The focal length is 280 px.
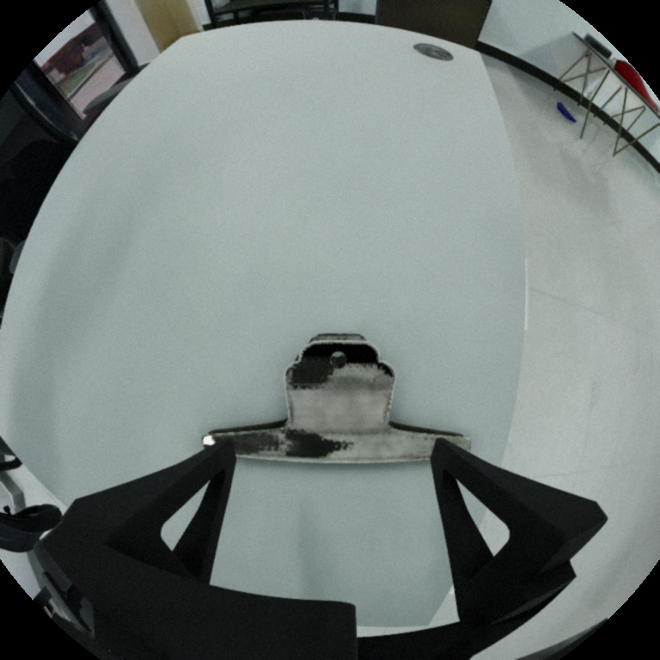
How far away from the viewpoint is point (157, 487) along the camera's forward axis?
0.058m

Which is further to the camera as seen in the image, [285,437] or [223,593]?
[285,437]

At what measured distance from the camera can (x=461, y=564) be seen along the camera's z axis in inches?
2.61

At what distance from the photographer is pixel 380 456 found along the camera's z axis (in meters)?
0.155

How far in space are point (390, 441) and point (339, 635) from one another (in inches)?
5.33

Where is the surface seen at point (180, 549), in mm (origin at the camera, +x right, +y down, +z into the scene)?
(-57, 83, 71)

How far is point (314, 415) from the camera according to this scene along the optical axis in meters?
0.149

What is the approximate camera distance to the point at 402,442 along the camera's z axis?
0.154 meters

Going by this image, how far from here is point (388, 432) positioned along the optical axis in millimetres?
153

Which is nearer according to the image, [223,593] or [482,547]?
[223,593]

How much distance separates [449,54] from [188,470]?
546 millimetres

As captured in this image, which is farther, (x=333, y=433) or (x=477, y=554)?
(x=333, y=433)

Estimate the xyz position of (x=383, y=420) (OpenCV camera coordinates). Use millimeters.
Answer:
(31, 52, 150)

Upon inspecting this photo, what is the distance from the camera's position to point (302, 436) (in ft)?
0.506

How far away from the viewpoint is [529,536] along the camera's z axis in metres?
0.041

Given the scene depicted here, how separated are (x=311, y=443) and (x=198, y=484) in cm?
8.7

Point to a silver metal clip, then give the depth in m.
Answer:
(349, 424), 0.151 m

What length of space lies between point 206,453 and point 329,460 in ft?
0.288
